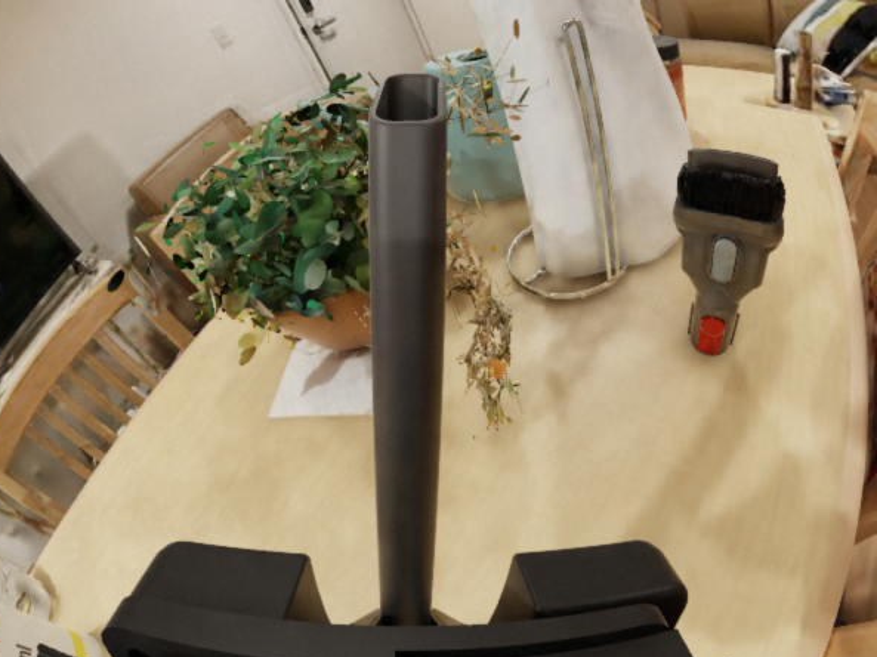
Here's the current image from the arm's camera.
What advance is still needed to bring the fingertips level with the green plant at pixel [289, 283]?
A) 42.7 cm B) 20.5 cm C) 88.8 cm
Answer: B
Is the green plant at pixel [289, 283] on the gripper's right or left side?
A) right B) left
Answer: B
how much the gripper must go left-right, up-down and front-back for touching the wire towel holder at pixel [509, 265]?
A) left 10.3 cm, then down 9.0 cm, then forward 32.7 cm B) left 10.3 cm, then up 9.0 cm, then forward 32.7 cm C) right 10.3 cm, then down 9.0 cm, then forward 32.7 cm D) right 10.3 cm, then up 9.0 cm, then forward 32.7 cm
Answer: D
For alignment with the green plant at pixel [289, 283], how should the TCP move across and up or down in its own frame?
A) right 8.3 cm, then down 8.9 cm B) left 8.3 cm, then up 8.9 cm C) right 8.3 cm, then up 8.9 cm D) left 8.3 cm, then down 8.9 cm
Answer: B
